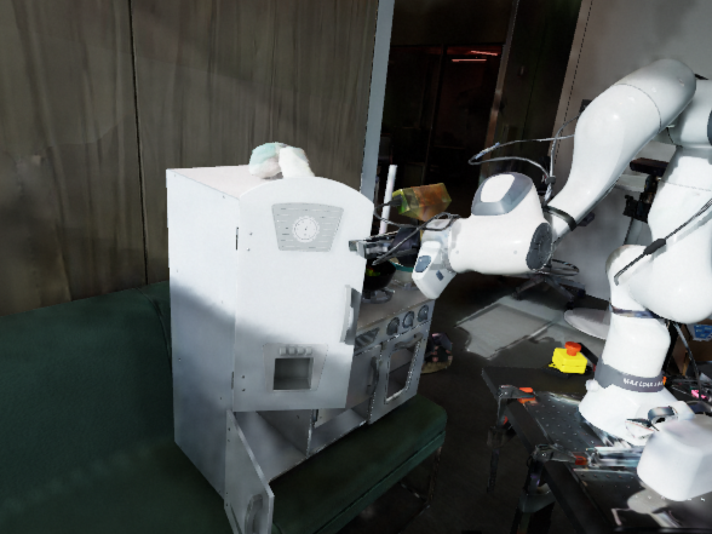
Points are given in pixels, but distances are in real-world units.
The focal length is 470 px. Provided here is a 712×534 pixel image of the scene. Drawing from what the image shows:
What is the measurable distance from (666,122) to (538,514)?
2.955ft

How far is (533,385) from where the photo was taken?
1.27m

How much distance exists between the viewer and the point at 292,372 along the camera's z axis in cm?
104.6

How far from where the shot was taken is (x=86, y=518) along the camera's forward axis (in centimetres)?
107.2

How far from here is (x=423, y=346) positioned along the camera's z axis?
1.56 m

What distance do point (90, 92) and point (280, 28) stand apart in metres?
0.68

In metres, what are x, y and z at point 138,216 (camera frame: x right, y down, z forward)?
(-0.663, -0.154, 1.402)

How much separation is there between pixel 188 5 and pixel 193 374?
104.5cm

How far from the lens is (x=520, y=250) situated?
0.67 meters

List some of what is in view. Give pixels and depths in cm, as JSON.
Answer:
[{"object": "emergency stop button", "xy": [566, 359], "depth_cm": 129.5}, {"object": "white toy kitchen", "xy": [297, 357], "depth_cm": 98.7}]

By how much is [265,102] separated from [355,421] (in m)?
1.11

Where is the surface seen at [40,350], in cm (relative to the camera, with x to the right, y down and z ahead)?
(-78.7, 20.9, 113.1)

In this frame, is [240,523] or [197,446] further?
[197,446]

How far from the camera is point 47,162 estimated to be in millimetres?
1182

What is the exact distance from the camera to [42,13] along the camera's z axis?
109.3 cm

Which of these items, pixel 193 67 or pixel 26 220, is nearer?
pixel 26 220

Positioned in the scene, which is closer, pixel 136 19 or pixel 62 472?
pixel 62 472

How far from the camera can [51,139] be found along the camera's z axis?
1175 millimetres
